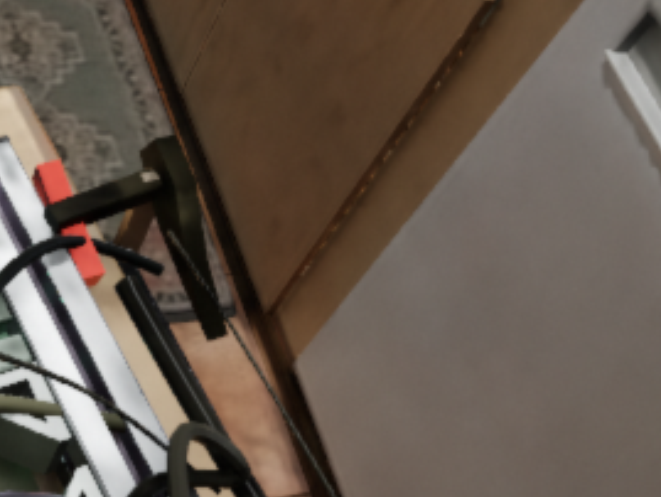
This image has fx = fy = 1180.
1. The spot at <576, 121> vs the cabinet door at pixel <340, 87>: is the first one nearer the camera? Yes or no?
Yes
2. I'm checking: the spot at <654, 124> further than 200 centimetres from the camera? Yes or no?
No
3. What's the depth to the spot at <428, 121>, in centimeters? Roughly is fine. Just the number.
134
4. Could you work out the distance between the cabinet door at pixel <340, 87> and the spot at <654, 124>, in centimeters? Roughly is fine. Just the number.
51
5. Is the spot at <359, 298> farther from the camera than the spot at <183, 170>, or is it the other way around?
spot at <359, 298>
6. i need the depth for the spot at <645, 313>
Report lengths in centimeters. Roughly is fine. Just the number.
106
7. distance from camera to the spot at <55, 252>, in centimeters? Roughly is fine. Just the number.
53
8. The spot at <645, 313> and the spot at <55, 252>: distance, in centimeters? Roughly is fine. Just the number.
66
